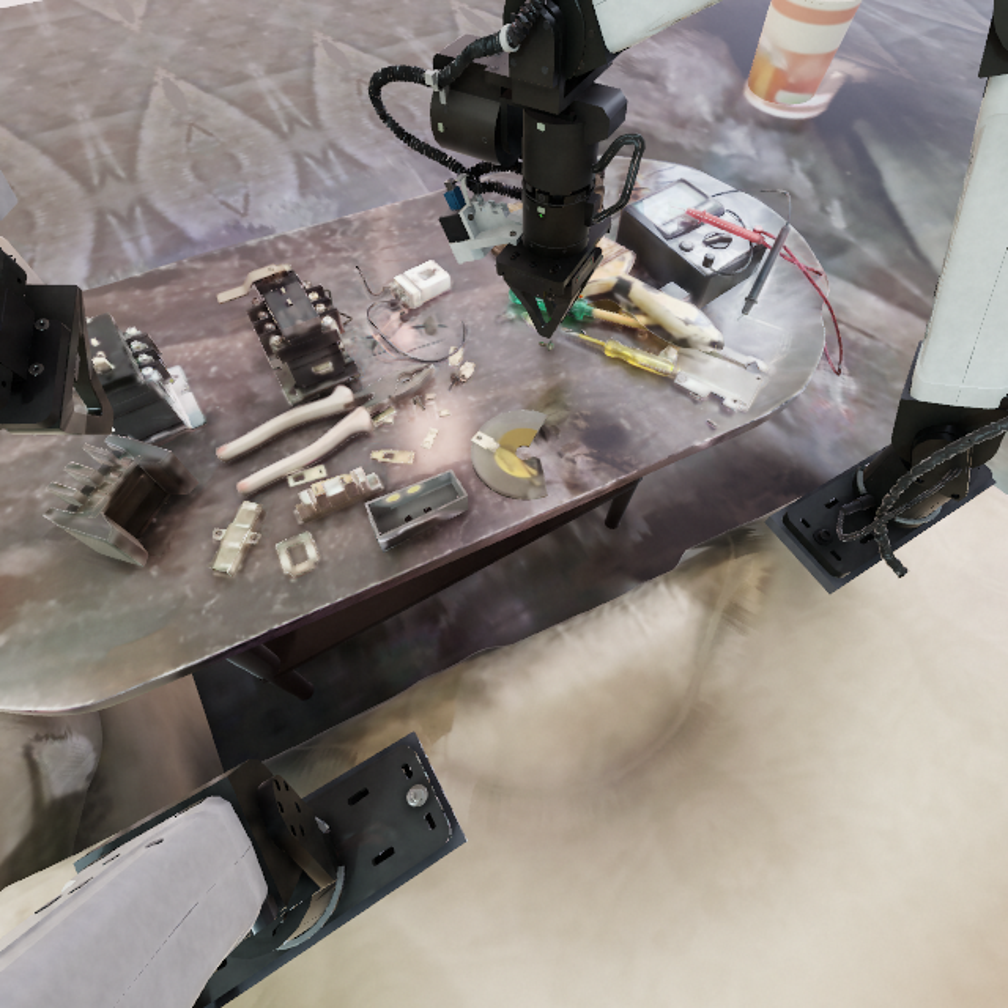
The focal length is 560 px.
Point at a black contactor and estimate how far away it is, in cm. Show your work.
Location: (315, 353)
Opposite edges: (264, 351), (332, 303)
Size in pixels = √((332 − 264)² + (351 − 303)²) = 83 px
Real size ≈ 7.8 cm
Depth = focal length × real size ÷ size in pixels = 560 × 7.8 ÷ 83 = 52.6 cm
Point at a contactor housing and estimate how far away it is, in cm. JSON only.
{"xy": [129, 511], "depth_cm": 47.4}
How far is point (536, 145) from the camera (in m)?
0.401
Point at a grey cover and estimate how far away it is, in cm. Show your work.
Location: (448, 496)
Opposite edges: (373, 529), (461, 485)
Size in pixels = √((461 − 373)² + (529 − 485)²) = 98 px
Real size ≈ 8.3 cm
Depth = focal length × real size ÷ size in pixels = 560 × 8.3 ÷ 98 = 47.4 cm
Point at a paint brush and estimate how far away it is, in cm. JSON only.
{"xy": [627, 290], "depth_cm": 60.1}
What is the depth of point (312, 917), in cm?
32.0
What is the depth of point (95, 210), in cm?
151.4
